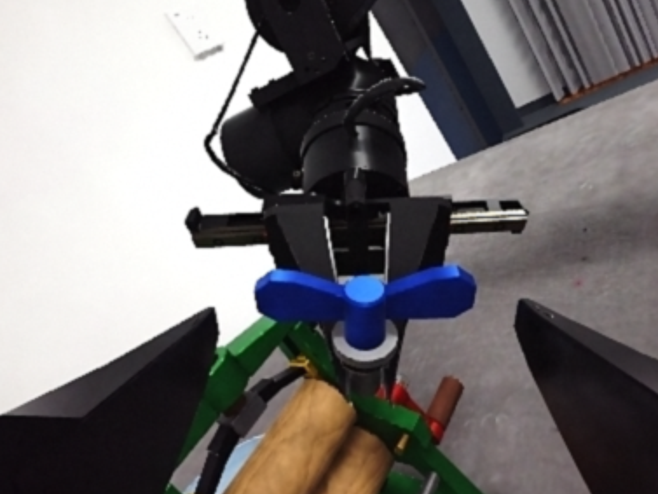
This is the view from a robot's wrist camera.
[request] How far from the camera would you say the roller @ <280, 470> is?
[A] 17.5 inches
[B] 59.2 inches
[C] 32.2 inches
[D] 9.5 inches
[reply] D
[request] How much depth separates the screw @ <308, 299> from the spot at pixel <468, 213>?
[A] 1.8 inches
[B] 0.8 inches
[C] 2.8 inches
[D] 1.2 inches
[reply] C
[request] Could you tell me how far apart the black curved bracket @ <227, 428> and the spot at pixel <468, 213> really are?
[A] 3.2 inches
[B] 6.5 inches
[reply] B
